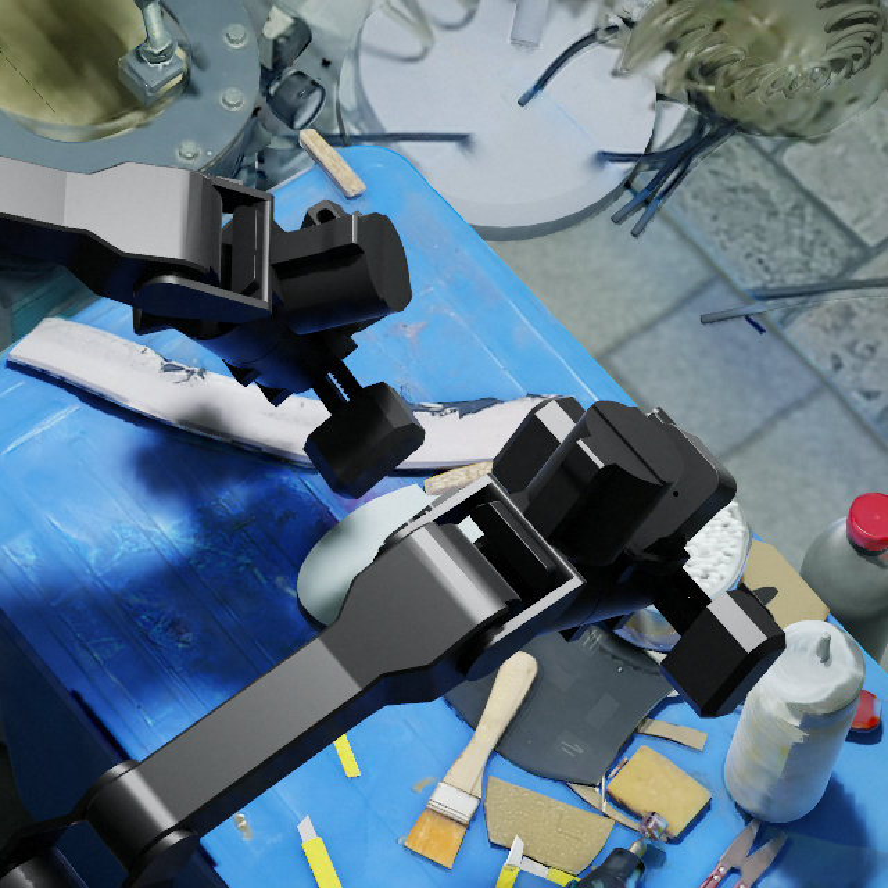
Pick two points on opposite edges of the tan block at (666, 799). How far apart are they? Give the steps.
Real span ≈ 5.4 cm
Endpoints: (624, 766), (693, 820)
Apparent span = √((693 − 624)² + (820 − 766)²) = 88 px
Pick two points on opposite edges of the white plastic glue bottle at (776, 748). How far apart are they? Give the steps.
Real span ≈ 6.3 cm
Endpoints: (734, 733), (833, 768)
Apparent span = √((833 − 734)² + (768 − 733)²) = 105 px
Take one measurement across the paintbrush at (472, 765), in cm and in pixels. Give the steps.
Real span ≈ 14.8 cm
Endpoints: (426, 858), (528, 653)
Apparent span = √((528 − 426)² + (858 − 653)²) = 229 px
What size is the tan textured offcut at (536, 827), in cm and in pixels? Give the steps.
Real span ≈ 7.6 cm
Endpoints: (482, 808), (600, 850)
Apparent span = √((600 − 482)² + (850 − 808)²) = 125 px
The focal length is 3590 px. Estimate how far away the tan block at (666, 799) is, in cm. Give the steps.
Depth = focal length × real span / apparent span = 3590 × 5.4 / 88 = 220.3 cm
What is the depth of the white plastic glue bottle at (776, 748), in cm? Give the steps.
Depth = focal length × real span / apparent span = 3590 × 6.3 / 105 = 215.4 cm
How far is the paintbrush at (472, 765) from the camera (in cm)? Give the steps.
Depth = focal length × real span / apparent span = 3590 × 14.8 / 229 = 232.0 cm
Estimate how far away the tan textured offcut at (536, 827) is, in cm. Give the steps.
Depth = focal length × real span / apparent span = 3590 × 7.6 / 125 = 218.3 cm
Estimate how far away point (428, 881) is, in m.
2.161
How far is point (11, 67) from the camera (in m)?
2.676
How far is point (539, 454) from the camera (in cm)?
190.5
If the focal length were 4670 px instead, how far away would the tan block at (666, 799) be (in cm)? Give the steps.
Depth = focal length × real span / apparent span = 4670 × 5.4 / 88 = 286.6 cm
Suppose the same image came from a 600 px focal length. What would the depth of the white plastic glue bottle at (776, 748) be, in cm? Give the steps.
Depth = focal length × real span / apparent span = 600 × 6.3 / 105 = 36.0 cm
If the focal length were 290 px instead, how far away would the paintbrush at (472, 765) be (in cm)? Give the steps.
Depth = focal length × real span / apparent span = 290 × 14.8 / 229 = 18.7 cm
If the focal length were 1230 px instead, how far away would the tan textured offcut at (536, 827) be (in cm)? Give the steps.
Depth = focal length × real span / apparent span = 1230 × 7.6 / 125 = 74.8 cm
